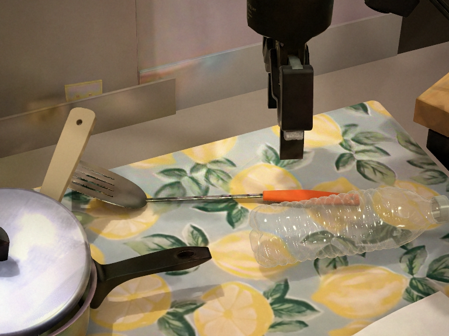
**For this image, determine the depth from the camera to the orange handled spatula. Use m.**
~1.161 m.

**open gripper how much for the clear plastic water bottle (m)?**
~0.061 m.

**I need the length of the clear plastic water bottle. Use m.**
~0.189 m.

